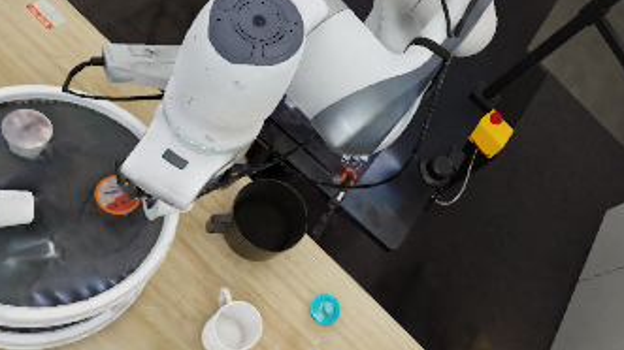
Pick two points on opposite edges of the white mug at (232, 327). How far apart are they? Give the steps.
True size ≈ 7.7 cm
Edge pixels: (211, 318), (259, 338)
Size in pixels = √((259 − 211)² + (338 − 318)²) = 52 px
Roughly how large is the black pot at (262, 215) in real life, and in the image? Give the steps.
True size ≈ 14.2 cm
Edge pixels: (231, 250), (296, 191)
Size in pixels = √((296 − 231)² + (250 − 191)²) = 88 px
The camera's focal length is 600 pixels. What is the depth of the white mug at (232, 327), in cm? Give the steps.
Distance = focal length × true size / size in pixels = 600 × 7.7 / 52 = 88.8 cm
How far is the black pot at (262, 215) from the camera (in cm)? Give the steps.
Distance = focal length × true size / size in pixels = 600 × 14.2 / 88 = 96.8 cm
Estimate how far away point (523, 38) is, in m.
1.789
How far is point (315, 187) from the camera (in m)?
1.243
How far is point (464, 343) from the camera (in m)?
2.146
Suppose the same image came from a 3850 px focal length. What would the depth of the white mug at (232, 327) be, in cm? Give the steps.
Distance = focal length × true size / size in pixels = 3850 × 7.7 / 52 = 570.1 cm
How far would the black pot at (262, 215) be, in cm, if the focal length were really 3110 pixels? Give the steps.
Distance = focal length × true size / size in pixels = 3110 × 14.2 / 88 = 501.8 cm
